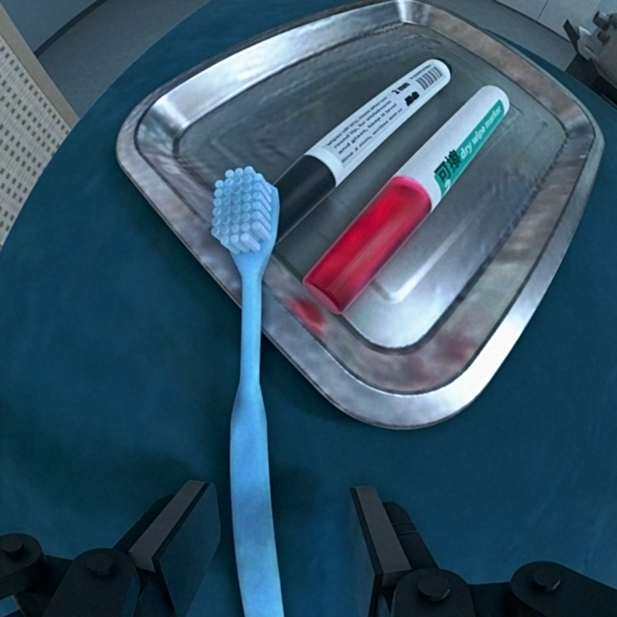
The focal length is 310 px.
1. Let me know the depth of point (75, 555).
3.2 inches
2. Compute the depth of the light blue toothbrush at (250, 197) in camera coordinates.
3.1 inches
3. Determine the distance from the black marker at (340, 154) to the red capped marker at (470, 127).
2.4 inches
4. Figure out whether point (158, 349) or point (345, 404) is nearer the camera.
Point (345, 404)
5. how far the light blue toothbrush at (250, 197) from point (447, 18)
9.1 inches
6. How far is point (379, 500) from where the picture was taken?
2.6 inches
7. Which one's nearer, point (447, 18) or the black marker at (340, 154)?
The black marker at (340, 154)
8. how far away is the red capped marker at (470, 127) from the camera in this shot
4.1 inches
